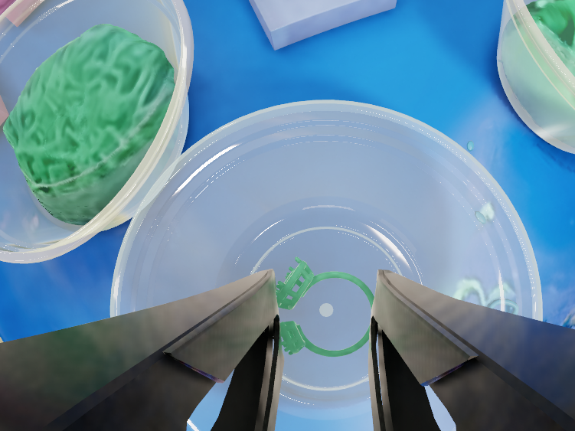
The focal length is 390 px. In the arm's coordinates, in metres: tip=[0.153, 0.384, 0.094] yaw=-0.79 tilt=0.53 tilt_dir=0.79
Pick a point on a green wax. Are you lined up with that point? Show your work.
Green wax: at (572, 26)
Spot straight below the gripper: (324, 288)
Gap right in the picture ≈ 0.113 m
Gap up in the picture ≈ 0.113 m
Picture right, in the arm's axes = (cos(yaw), sin(yaw)) = (cos(-0.79), sin(-0.79)) = (0.704, -0.710)
Picture up, in the arm's axes = (-sin(yaw), cos(yaw)) = (0.710, 0.704)
Move = gap right × picture right + gap up × picture up = 0.113 × (0.704, -0.710) + 0.113 × (0.710, 0.704) = (0.160, -0.001) m
New position = tip + move = (0.153, 0.384) + (0.160, -0.001) = (0.313, 0.383) m
Length of the move = √(0.160² + (-0.001)²) = 0.160 m
Lined up (within 0.02 m)? 0.160 ≥ 0.02, so no
